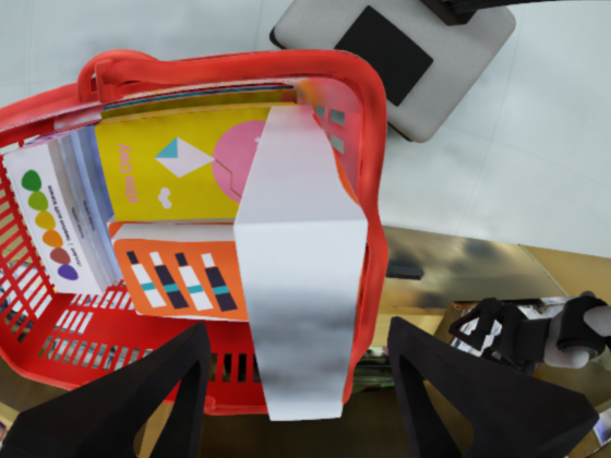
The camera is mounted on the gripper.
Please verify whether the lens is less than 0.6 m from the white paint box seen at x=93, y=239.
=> Yep.
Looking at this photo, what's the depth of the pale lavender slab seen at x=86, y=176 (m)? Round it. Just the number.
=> 0.32
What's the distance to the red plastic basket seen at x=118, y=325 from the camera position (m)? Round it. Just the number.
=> 0.36
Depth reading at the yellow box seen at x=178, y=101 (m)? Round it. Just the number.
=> 0.29
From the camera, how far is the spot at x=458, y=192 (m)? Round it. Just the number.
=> 1.01
